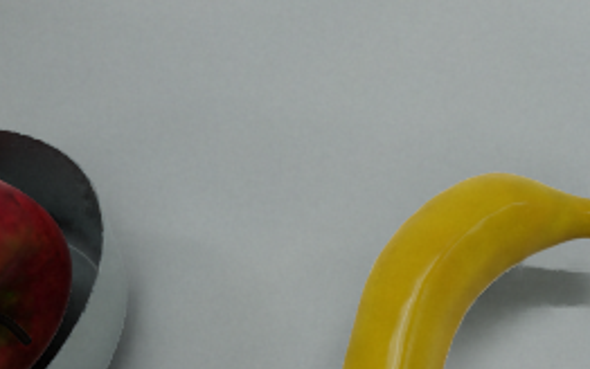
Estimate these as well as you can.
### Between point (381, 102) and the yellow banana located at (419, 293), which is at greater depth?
Point (381, 102).

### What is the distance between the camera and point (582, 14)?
About 29.3 centimeters.

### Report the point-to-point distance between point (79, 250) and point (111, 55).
About 11.7 centimeters.

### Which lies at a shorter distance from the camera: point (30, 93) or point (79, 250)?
Point (79, 250).

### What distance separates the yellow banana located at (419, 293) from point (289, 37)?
About 19.6 centimeters.

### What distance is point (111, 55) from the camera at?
About 30.7 centimeters.

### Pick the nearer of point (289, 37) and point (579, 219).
Point (579, 219).

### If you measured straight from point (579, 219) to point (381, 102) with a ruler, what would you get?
About 12.3 centimeters.

